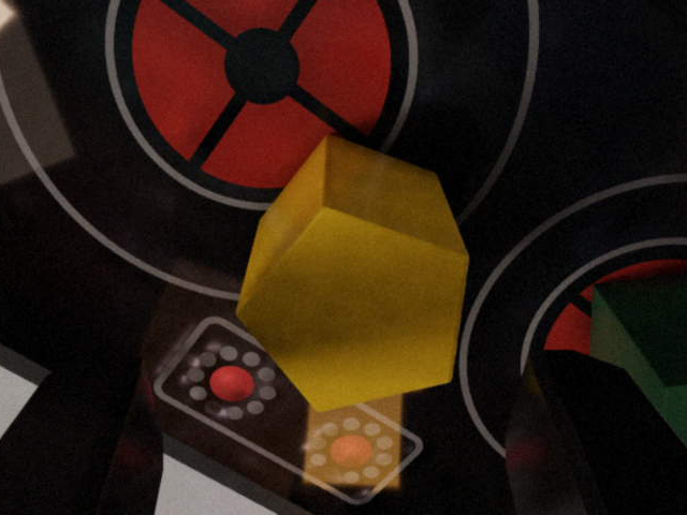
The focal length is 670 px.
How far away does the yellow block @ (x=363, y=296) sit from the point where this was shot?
10.9 centimetres

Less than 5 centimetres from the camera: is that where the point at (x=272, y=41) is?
No

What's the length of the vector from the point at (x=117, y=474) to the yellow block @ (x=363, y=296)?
4.7 centimetres

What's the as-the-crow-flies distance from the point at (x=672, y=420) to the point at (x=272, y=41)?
10.3 centimetres

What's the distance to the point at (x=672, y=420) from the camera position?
12.3 centimetres

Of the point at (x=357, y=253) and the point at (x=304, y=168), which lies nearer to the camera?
The point at (x=357, y=253)

